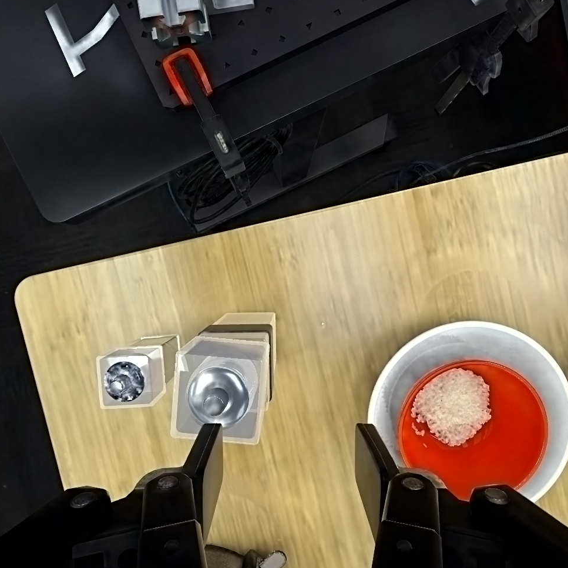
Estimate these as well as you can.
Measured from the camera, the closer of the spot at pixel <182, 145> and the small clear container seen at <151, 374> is the small clear container seen at <151, 374>.
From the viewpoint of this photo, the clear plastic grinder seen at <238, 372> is 19 centimetres away.
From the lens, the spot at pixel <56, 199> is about 34 centimetres away.
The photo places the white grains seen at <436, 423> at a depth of 33 centimetres.
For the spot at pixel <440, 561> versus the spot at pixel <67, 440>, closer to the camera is the spot at pixel <440, 561>.
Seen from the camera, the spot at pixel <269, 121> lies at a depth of 34 centimetres.
